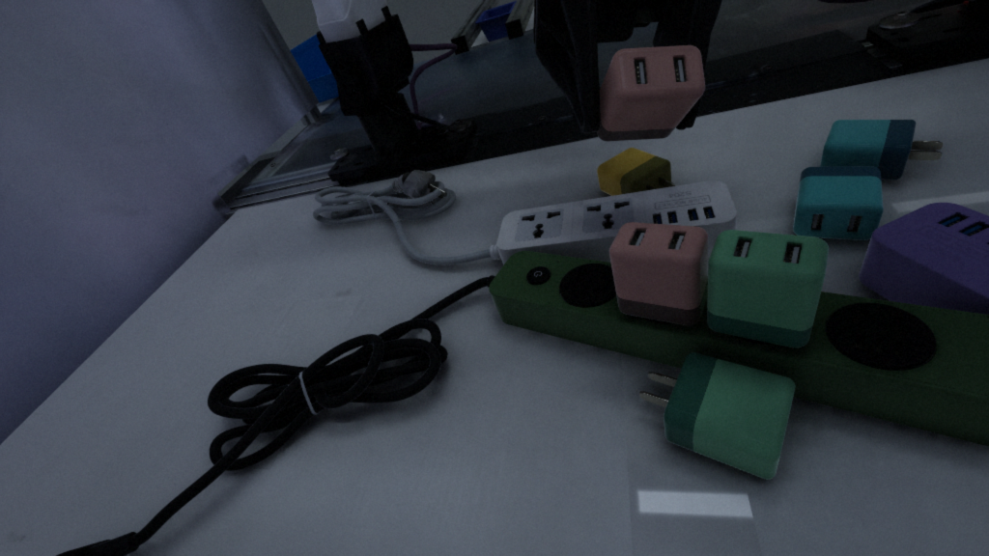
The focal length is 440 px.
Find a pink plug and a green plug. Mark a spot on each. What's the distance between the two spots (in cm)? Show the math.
Pink plug: pixel (627, 103), depth ≈ 20.4 cm
Green plug: pixel (749, 269), depth ≈ 18.0 cm
Gap across the image ≈ 8.9 cm
Depth gap = 20.4 − 18.0 = 2.4 cm
Total distance = √(gap across the image² + depth gap²) = √(8.9² + 2.4²) = 9.2 cm
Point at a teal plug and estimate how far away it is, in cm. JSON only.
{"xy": [850, 138], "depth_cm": 30.1}
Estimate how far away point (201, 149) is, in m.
0.615
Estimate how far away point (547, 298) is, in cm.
26.9
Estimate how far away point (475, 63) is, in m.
0.819
